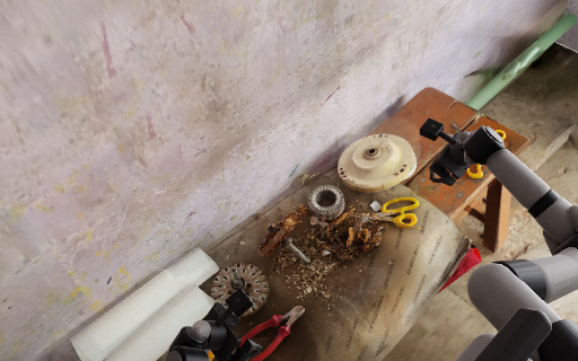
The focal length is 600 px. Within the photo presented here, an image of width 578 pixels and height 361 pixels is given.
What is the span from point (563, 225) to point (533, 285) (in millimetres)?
233

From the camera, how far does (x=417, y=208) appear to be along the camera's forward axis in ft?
5.04

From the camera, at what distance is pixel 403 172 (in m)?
1.51

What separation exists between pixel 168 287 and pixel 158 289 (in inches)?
0.93

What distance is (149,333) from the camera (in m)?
1.34

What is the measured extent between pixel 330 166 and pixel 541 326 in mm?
987

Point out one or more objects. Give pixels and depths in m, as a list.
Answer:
- slotted stator ring (335, 212): 1.531 m
- reddish-brown motor core (281, 237): 1.418 m
- yellow handled scissors (411, 217): 1.510 m
- red-handled cutting pliers (285, 331): 1.348 m
- cream fan motor casing (390, 161): 1.533 m
- white tube (156, 298): 1.380 m

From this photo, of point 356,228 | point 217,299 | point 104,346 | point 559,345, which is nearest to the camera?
point 559,345

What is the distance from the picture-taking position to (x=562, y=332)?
84.5 cm

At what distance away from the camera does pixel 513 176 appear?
1161 millimetres

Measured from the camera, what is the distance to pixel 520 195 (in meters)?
1.16

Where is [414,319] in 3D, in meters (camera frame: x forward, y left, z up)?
(1.446, -0.304, -0.337)

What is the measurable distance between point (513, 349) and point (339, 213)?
87.1cm

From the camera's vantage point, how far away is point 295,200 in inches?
63.00

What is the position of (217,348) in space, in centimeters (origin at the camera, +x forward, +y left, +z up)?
(119.8, 14.4, -33.6)

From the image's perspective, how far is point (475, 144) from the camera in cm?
118.7

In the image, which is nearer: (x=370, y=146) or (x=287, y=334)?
(x=287, y=334)

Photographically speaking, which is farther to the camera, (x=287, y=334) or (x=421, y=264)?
(x=421, y=264)
